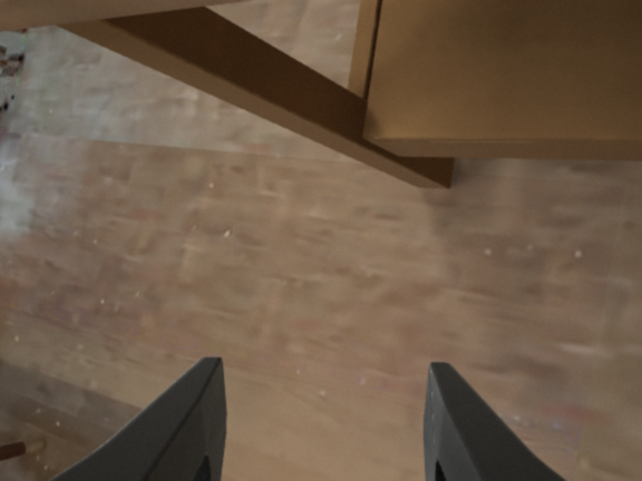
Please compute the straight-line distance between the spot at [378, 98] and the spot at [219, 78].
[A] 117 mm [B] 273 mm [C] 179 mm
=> B
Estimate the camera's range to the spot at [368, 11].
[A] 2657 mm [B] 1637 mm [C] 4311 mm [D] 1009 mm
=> D
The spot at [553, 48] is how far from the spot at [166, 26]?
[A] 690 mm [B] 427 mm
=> B
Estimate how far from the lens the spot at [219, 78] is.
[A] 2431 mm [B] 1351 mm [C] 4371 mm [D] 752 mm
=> D
